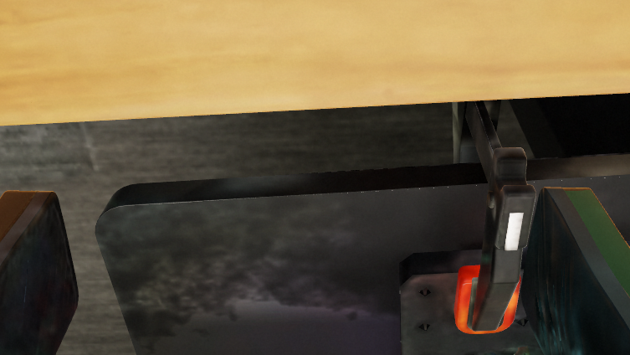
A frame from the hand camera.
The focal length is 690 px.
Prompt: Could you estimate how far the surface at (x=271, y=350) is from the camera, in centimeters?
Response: I'd say 39.4 centimetres.

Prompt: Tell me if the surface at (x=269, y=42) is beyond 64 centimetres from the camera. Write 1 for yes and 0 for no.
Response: 0

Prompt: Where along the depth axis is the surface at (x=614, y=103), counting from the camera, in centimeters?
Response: It's roughly 51.4 centimetres from the lens.

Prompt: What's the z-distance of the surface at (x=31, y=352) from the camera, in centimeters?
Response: Roughly 9.1 centimetres.

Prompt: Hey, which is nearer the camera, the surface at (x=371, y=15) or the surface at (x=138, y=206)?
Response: The closer one is the surface at (x=371, y=15).

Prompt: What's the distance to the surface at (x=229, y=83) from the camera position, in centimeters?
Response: The camera is 30.0 centimetres from the surface at (x=229, y=83).

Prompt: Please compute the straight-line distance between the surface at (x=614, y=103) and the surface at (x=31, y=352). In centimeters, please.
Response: Approximately 50.2 centimetres.

